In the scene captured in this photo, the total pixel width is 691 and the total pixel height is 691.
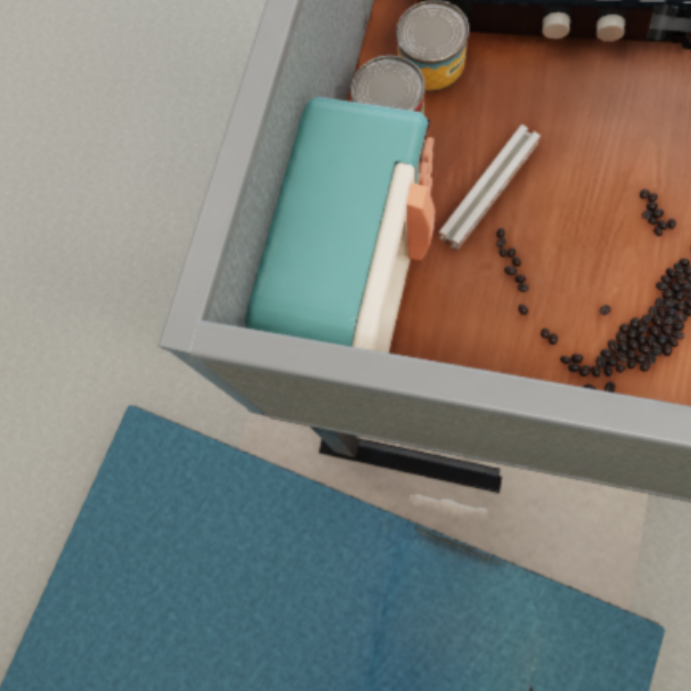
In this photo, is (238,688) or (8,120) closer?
(238,688)

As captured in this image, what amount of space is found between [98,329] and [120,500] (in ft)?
1.12

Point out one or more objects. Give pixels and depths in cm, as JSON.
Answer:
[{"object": "grooved bar", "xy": [455, 236], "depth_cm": 72.0}]

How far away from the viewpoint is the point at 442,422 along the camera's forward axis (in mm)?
562

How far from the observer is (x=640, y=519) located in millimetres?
1359

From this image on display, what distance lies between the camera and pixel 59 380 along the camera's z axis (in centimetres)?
150.5

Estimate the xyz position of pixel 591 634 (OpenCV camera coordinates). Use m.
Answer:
(0.384, 0.451, 1.293)

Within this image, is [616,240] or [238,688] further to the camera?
[238,688]

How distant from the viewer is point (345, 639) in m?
1.32

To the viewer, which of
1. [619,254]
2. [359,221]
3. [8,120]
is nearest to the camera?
[359,221]

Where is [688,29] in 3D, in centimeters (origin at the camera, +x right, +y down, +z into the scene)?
(25.0, -23.1, 57.1)

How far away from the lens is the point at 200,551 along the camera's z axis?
4.500ft

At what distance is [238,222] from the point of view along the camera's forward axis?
529 mm

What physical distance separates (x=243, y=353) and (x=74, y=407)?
1.11 m

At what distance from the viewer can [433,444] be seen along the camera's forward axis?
2.329 ft

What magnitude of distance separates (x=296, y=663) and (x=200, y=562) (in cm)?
22.8

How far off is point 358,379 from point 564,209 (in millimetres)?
361

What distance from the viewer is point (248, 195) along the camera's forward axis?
536 mm
